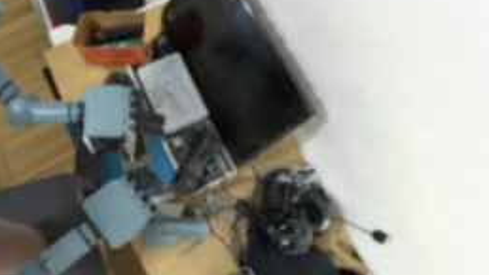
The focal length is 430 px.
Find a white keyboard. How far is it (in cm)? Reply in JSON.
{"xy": [184, 137], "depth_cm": 104.4}
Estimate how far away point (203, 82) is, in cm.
105.3
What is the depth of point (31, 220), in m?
1.280
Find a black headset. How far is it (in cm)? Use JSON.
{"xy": [315, 213], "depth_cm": 104.2}
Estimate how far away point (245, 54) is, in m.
0.949
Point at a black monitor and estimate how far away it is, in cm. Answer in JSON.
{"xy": [235, 82], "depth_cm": 98.9}
